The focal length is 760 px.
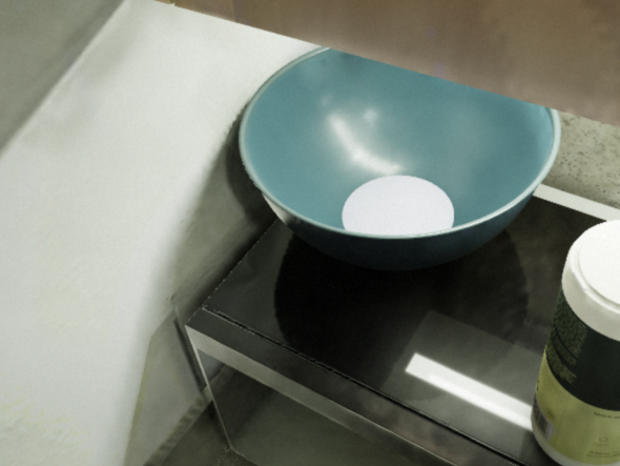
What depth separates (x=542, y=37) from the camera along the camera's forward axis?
0.40 meters

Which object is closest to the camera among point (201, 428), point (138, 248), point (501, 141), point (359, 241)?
point (359, 241)

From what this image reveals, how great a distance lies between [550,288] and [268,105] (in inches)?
12.97

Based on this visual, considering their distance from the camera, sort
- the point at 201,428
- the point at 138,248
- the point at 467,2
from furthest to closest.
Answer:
the point at 201,428, the point at 138,248, the point at 467,2

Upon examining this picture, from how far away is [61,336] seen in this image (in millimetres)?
639

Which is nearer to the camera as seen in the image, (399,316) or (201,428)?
(399,316)

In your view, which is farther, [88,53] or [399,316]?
[399,316]

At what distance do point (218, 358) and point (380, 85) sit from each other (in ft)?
1.13

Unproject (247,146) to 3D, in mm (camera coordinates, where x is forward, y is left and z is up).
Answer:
(716, 59, 81)

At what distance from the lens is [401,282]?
73.9 centimetres

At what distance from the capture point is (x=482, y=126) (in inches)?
31.43

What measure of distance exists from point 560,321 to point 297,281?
0.31 m

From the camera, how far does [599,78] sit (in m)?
0.40

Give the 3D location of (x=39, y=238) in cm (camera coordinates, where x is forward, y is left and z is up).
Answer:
(57.8, 20.5, -0.4)

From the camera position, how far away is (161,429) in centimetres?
83.6

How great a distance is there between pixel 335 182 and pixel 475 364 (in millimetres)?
259

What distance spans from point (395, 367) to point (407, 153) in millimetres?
267

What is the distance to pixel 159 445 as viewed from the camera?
84.4cm

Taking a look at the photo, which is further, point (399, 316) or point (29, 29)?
point (399, 316)

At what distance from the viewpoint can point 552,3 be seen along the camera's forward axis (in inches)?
15.05

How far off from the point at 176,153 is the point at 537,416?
0.38m

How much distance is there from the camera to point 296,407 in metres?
0.69

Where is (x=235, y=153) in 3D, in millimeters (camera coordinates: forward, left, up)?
(768, 75, 81)
